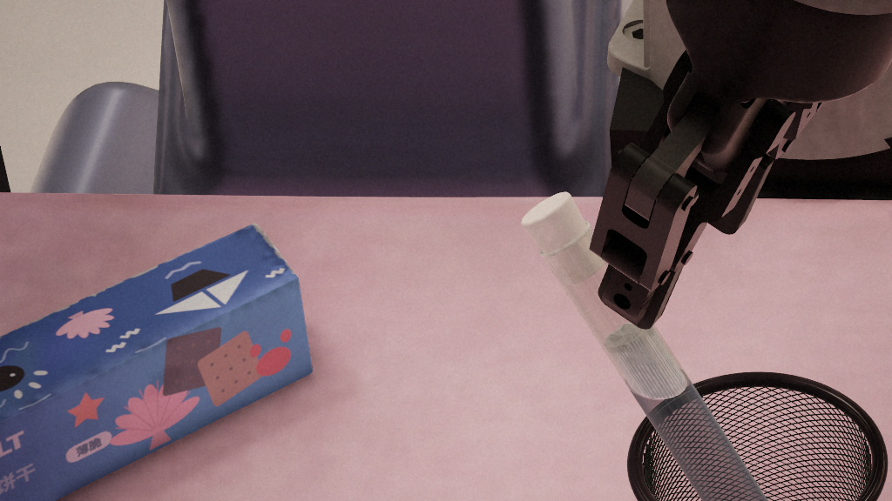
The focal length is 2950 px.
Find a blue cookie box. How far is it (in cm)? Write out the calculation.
Position in the image: (93, 402)
Opposite edges: (103, 288), (173, 441)
Size in pixels = sqrt((173 - 103)^2 + (441 - 288)^2) = 168 px
Actual size ≈ 6.9 cm
Distance = focal length * actual size / size in pixels = 2950 * 6.9 / 168 = 121.2 cm
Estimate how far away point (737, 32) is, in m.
0.873
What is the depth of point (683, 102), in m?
0.899
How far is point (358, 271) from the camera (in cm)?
128.4
